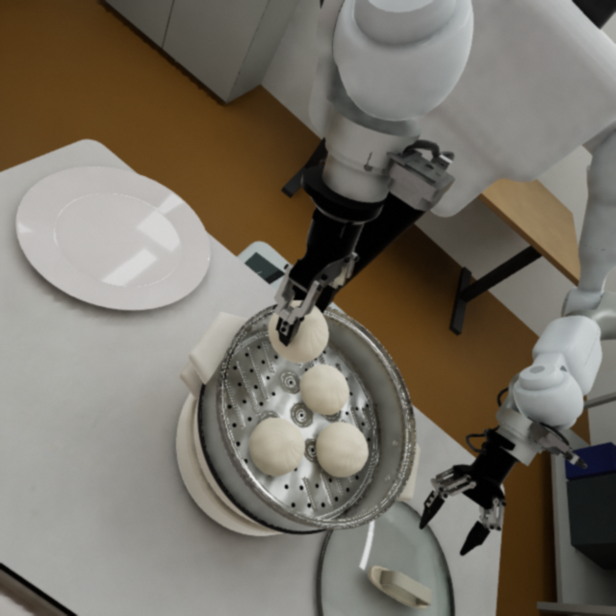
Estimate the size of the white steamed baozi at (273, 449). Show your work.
Actual span ≈ 6.6 cm
Edge pixels: (261, 471), (290, 423)
Span in pixels = √((290 - 261)² + (471 - 423)²) = 56 px
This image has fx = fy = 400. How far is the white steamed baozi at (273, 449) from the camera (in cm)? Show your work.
Distance = focal length × actual span / span in pixels = 400 × 6.6 / 56 = 47.1 cm
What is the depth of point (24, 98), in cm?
166.8
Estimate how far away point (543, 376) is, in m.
0.61
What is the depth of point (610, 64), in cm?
59.4
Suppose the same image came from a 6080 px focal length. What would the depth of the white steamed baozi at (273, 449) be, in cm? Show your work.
Distance = focal length × actual span / span in pixels = 6080 × 6.6 / 56 = 716.6 cm
